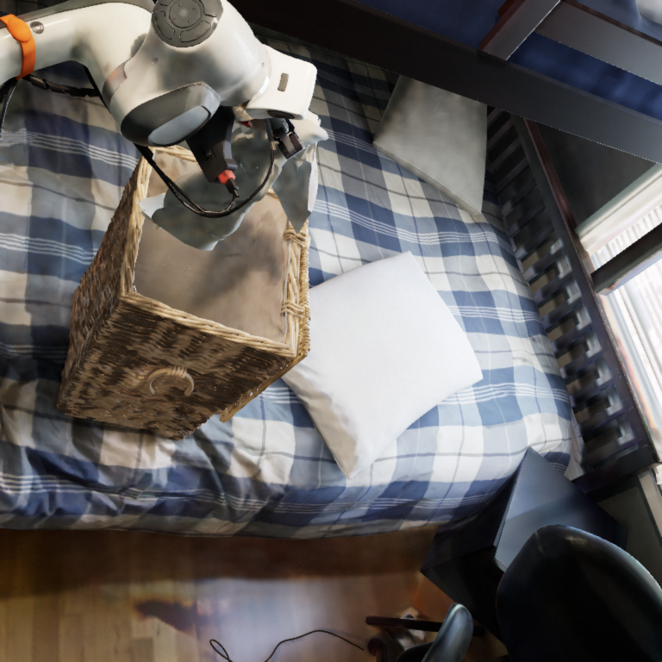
(1) How long would a straight line from point column 164, row 348 to point column 117, row 534 be (m)? Number only.
Solution: 1.08
(2) Give an estimate of the distance between point column 274, row 468 and the white pillow seen at column 372, row 311. I need it in m. Number only.
Solution: 0.49
(3) For the grey pillow seen at column 423, row 116 and point column 117, row 534, whose distance to the camera is larger?
Solution: grey pillow seen at column 423, row 116
(4) Say the depth of point column 274, row 468. I need it in m. Number only.
Solution: 1.78
(5) How far back from the lens is point column 339, row 459 (m)? Number only.
Solution: 1.84
